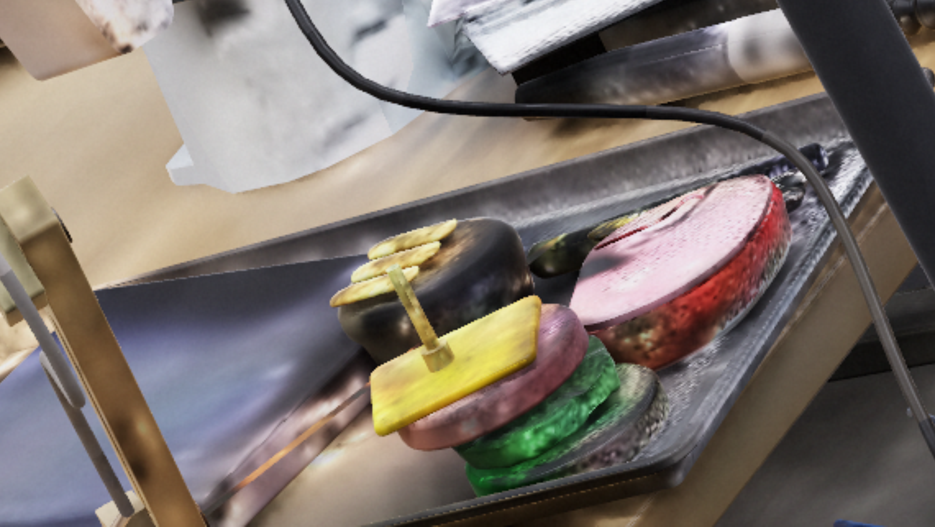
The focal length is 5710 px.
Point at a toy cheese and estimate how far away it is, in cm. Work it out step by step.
Location: (484, 357)
Edge pixels: (372, 405), (539, 325)
Size in pixels = √((539 - 372)² + (405 - 325)²) = 185 px
Physical size ≈ 7.7 cm
Distance from the camera = focal length × physical size / size in pixels = 5710 × 7.7 / 185 = 237.7 cm
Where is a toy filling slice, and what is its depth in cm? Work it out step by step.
Location: (486, 404)
Edge pixels: (430, 451), (580, 321)
Size in pixels = √((580 - 430)² + (451 - 321)²) = 198 px
Physical size ≈ 8.1 cm
Distance from the camera = focal length × physical size / size in pixels = 5710 × 8.1 / 198 = 233.6 cm
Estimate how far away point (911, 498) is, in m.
3.815
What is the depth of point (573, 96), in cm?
266.5
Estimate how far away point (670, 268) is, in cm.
236.2
